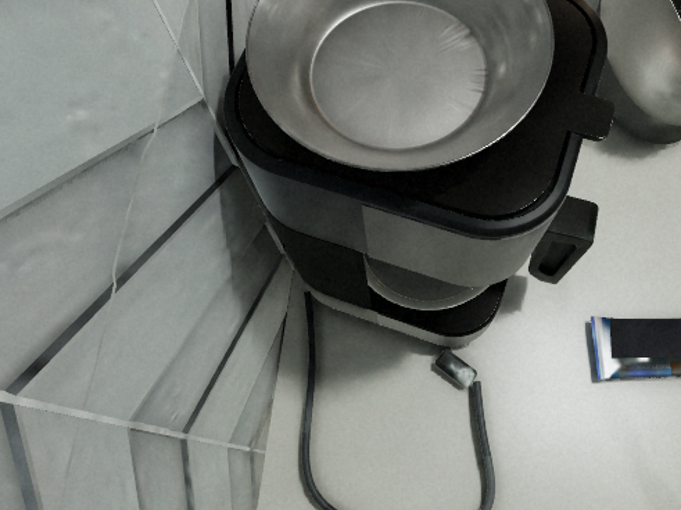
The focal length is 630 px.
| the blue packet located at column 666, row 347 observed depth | 476 millimetres |
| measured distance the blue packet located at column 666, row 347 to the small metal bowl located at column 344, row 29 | 351 millimetres |
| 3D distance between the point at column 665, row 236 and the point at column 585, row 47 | 286 millimetres |
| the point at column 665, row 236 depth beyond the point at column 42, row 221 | 334 millimetres |
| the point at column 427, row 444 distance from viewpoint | 483 millimetres |
